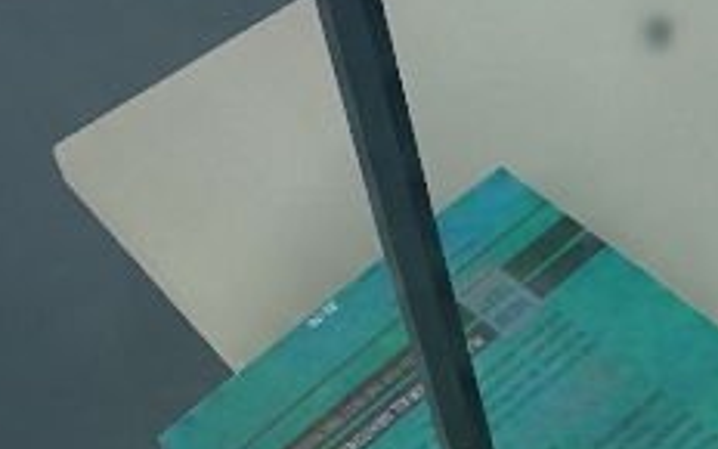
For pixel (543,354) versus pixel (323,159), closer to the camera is pixel (543,354).
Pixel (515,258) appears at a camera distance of 93.8 centimeters.
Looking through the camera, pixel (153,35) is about 223.2 centimeters away.
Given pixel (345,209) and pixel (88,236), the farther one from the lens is pixel (88,236).
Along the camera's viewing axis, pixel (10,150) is 216.9 centimeters out.
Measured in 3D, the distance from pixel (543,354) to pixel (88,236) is 121.5 centimeters.
